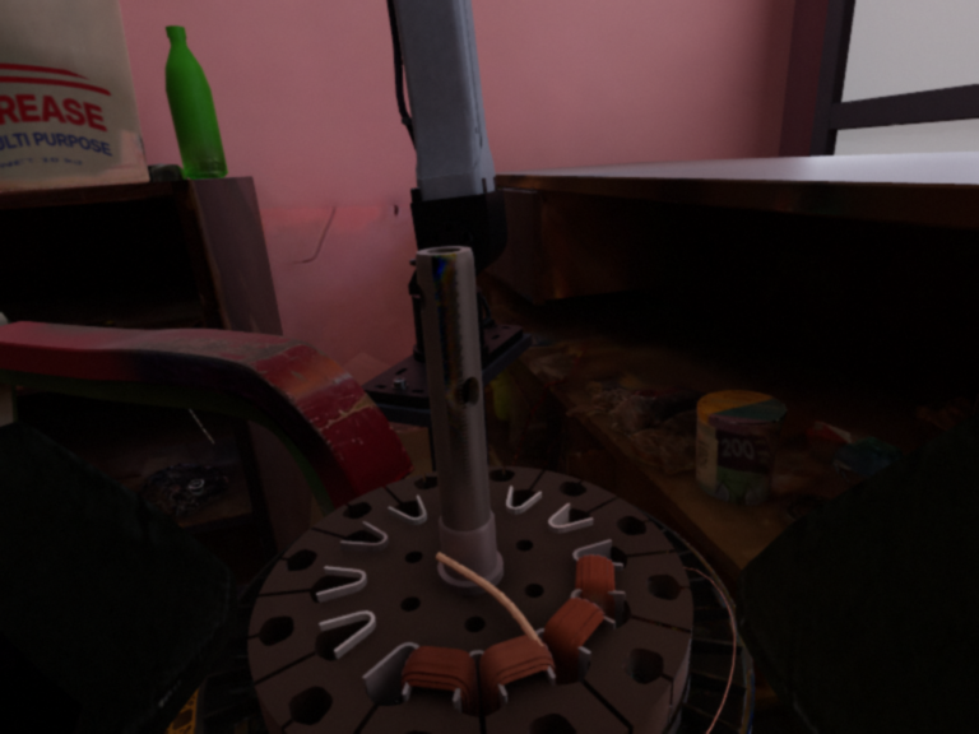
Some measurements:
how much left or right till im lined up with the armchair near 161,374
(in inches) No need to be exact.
Left: 8in.
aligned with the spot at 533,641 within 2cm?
Nope.
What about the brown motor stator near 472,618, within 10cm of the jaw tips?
Yep.
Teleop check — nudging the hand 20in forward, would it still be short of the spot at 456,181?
Nope.
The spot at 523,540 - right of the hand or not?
Yep.
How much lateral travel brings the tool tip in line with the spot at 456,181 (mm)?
Left: 23mm.
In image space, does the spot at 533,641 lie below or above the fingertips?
Below.
